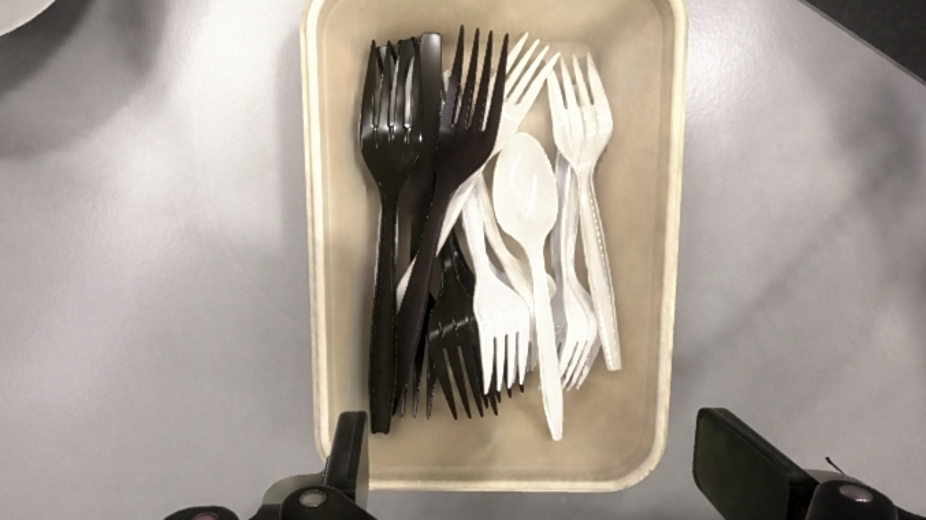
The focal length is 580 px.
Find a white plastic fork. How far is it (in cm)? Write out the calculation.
Position in the image: (576, 136)
Opposite edges: (574, 54), (611, 370)
Span in the image = √((611 - 574)² + (370 - 54)²) = 318 px
Real span ≈ 14.5 cm
Depth = focal length × real span / span in the image = 580 × 14.5 / 318 = 26.4 cm
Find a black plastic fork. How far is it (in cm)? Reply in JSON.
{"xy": [386, 151], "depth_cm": 25.3}
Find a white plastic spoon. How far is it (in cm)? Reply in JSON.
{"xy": [527, 173], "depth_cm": 28.0}
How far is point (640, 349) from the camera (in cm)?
25.6
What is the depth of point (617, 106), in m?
0.259
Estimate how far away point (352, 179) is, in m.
0.263
